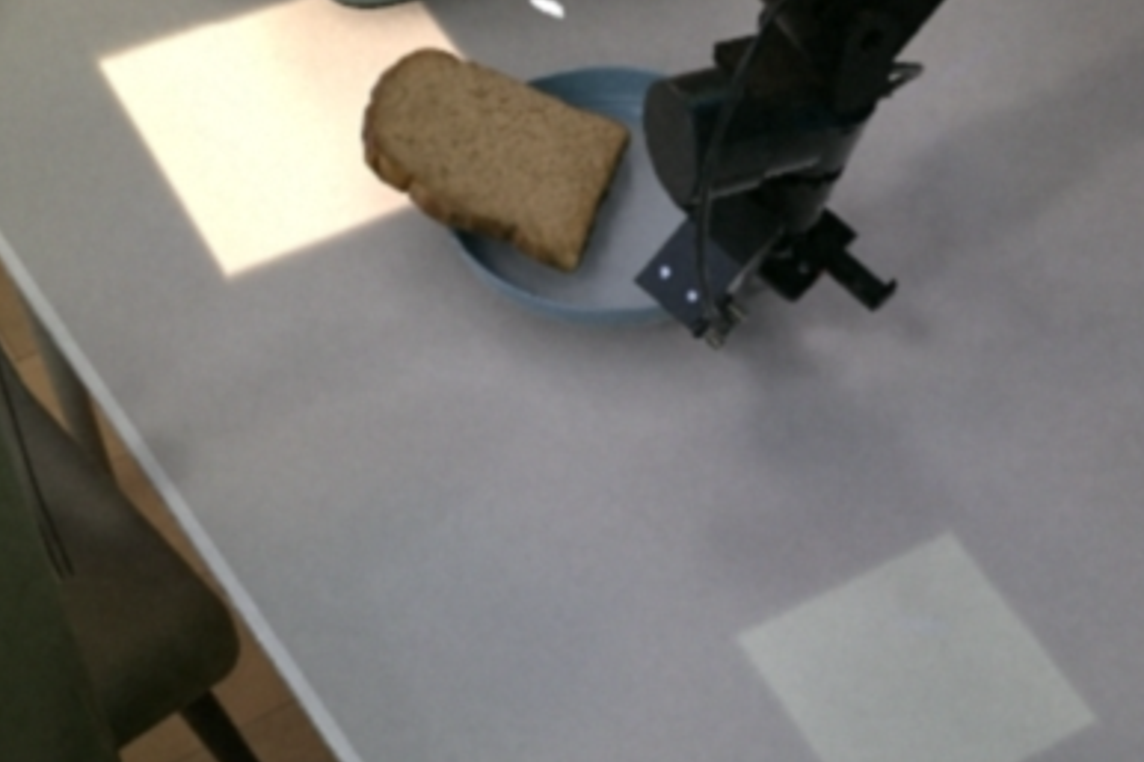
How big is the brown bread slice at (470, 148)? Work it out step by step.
True size ≈ 14.9 cm
Opposite edges: (367, 106), (601, 202)
Size in the image = √((601 − 367)² + (202 − 106)²) = 253 px
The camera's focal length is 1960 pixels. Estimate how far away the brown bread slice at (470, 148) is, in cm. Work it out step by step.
Depth = focal length × true size ÷ size in the image = 1960 × 14.9 ÷ 253 = 115.4 cm
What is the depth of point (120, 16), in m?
1.32
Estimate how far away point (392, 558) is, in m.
1.09
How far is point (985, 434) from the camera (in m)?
1.16
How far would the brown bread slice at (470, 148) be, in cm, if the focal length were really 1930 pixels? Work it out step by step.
Depth = focal length × true size ÷ size in the image = 1930 × 14.9 ÷ 253 = 113.7 cm
